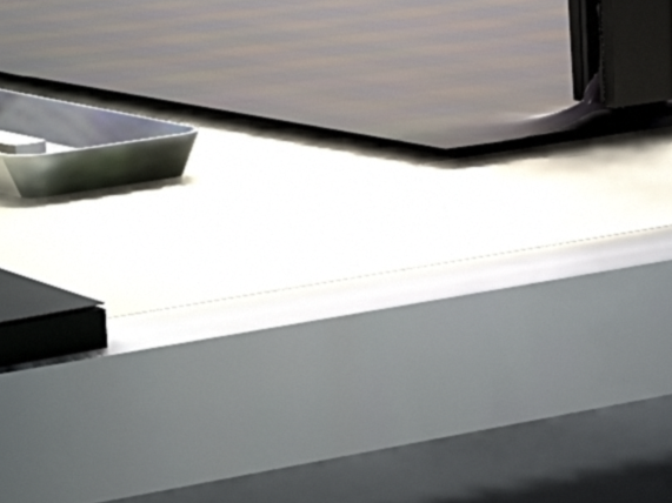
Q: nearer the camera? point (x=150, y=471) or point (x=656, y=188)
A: Point (x=150, y=471).
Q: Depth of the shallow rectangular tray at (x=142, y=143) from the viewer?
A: Approx. 5.5 ft.
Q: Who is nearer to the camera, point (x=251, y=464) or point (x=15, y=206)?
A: Point (x=251, y=464).
